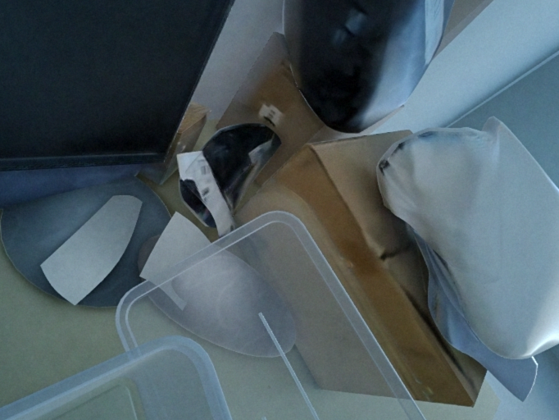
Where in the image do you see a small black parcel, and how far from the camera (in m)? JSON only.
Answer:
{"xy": [216, 176], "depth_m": 0.395}

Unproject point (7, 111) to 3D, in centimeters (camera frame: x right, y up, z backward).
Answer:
(-23.7, 8.7, -20.1)

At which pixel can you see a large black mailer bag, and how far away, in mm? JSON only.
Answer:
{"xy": [378, 45], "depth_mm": 336}

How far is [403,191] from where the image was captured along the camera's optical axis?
319 millimetres

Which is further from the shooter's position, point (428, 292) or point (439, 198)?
point (428, 292)

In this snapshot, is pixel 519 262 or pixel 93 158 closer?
pixel 519 262

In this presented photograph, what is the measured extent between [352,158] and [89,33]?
301mm

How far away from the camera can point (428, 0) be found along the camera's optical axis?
37.1 cm

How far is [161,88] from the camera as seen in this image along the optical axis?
262 millimetres

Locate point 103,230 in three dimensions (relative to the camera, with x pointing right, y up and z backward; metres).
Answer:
(-0.222, -0.025, -0.313)

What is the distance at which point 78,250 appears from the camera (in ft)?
0.94

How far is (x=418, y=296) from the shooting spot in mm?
322

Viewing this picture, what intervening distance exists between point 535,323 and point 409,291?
87 millimetres

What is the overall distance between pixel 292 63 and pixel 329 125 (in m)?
0.12

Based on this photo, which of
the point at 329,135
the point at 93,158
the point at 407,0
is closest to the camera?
the point at 93,158

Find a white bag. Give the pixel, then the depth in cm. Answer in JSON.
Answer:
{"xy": [475, 236], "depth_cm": 27.6}

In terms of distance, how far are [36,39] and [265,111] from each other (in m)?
0.36

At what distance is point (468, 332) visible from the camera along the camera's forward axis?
0.30 m

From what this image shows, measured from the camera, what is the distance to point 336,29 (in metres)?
0.34

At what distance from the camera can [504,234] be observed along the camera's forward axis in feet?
0.91
